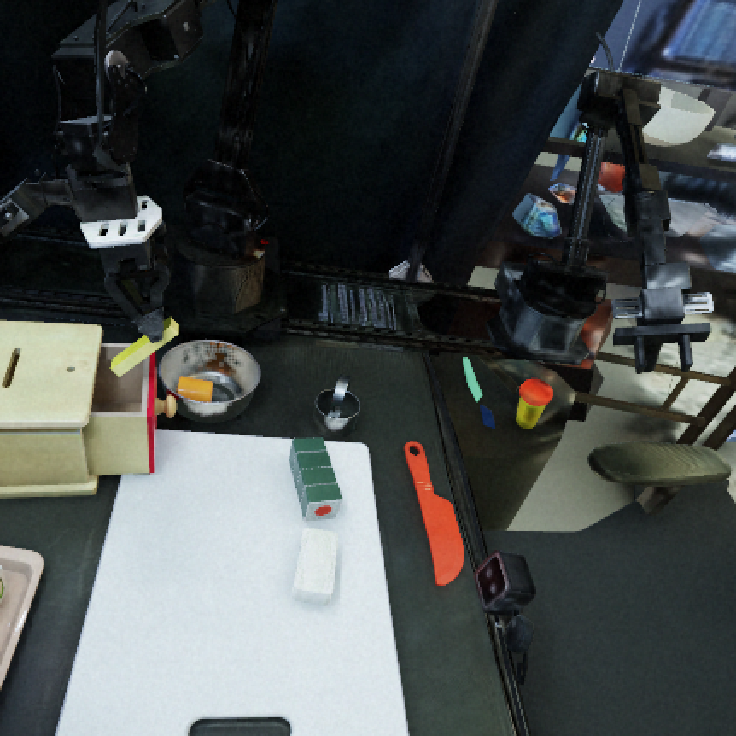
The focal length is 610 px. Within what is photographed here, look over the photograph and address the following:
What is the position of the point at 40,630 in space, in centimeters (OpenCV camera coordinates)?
(-28.2, 22.7, 50.5)

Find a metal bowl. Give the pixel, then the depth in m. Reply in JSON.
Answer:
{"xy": [214, 356], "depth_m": 0.792}

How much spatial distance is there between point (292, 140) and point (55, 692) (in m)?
0.789

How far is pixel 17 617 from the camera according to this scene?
0.497 meters

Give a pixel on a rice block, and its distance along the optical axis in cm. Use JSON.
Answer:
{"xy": [311, 578], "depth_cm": 56.7}

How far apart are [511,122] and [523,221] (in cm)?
32.6

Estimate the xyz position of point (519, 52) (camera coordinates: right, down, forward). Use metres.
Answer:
(0.225, -0.467, 0.934)

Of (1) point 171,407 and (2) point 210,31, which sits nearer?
(1) point 171,407

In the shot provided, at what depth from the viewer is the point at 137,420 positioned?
1.942ft

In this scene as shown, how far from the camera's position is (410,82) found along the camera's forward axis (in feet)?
2.905

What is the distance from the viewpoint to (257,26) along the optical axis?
0.738 metres

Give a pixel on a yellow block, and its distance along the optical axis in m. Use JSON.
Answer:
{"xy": [130, 356], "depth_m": 0.586}

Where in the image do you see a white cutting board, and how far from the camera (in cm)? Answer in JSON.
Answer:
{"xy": [164, 589], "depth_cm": 54.9}

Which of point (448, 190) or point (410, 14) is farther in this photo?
point (448, 190)

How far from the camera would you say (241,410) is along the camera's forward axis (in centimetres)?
73.9

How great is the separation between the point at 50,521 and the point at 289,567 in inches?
9.46

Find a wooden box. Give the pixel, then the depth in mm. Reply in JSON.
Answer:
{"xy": [52, 395], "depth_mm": 568}

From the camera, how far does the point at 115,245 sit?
0.478 meters

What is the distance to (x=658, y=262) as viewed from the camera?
725mm

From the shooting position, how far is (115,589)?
539mm

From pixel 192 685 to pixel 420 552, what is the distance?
10.56 inches

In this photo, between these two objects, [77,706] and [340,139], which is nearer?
[77,706]
